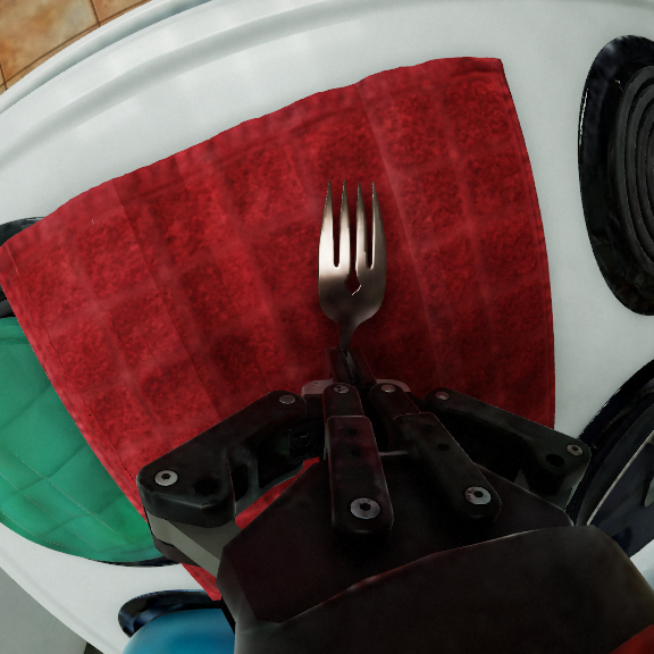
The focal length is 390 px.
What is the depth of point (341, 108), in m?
0.144
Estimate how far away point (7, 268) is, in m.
0.141
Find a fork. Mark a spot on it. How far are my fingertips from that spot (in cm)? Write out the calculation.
Where the fingertips would meet: pixel (339, 368), depth: about 17.1 cm
Fork: pixel (369, 298), depth: about 14.6 cm
Forward = object depth - fingertip depth = 14.6 - 17.1 = -2.5 cm
Right of the fingertips: about 0.8 cm
Down from the fingertips: about -2.9 cm
Straight-line distance = sqrt(forward^2 + right^2 + down^2) = sqrt((-2.5)^2 + 0.8^2 + (-2.9)^2) = 3.9 cm
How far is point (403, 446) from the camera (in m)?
0.096
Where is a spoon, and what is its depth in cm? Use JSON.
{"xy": [653, 483], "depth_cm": 21.9}
